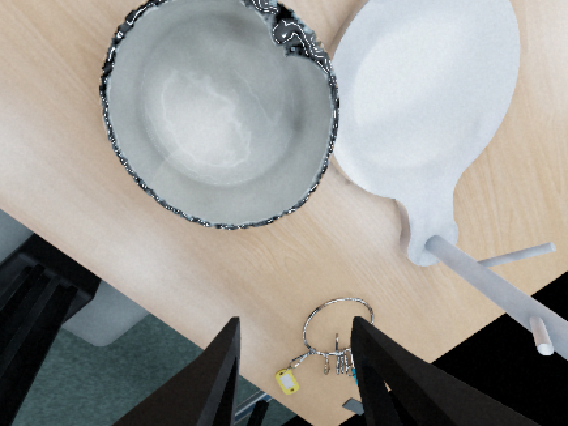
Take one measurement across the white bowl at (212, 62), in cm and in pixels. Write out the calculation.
Actual size ≈ 12.5 cm
Opposite edges: (100, 106), (339, 106)
Size in the image = 339 - 100 = 239 px
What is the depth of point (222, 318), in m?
0.330
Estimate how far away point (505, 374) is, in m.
1.109
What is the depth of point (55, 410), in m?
1.131
